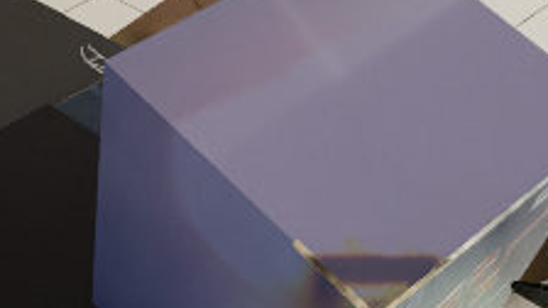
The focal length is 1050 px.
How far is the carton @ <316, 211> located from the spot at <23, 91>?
65.8 centimeters
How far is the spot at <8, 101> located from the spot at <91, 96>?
9.7 centimeters
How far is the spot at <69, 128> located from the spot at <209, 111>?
45.3 centimeters
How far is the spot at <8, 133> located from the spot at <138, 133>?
43.7 centimeters
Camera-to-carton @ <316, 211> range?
57.1 centimeters
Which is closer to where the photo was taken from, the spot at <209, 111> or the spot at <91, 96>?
The spot at <209, 111>
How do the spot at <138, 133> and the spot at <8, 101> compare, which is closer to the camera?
The spot at <138, 133>
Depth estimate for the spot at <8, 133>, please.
102.6 centimeters
